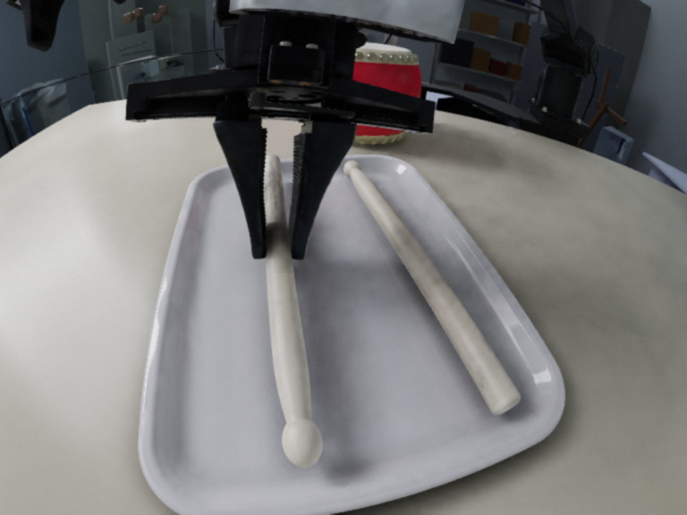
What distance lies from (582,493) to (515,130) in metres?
0.523

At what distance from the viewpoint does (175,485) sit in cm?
8.9

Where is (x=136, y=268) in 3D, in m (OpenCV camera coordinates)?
(-0.137, 0.007, 0.185)

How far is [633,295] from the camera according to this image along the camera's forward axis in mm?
189

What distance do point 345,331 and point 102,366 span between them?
132mm

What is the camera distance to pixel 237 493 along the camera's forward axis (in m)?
0.093

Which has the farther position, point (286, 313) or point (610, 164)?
point (610, 164)

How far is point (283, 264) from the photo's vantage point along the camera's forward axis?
0.160 meters

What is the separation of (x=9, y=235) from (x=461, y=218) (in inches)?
16.96

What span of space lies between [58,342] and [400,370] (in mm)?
195

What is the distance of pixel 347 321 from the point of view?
0.164 metres

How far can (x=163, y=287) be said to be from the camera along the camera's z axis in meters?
0.158

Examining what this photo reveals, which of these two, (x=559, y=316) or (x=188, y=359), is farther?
(x=559, y=316)

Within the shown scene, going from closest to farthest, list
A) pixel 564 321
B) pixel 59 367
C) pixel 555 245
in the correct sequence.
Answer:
pixel 59 367, pixel 564 321, pixel 555 245

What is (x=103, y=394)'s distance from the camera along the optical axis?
12.0 cm

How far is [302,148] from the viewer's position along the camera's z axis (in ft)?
0.478

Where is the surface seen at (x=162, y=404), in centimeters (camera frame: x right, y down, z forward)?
(-7.7, 6.3, 11.4)
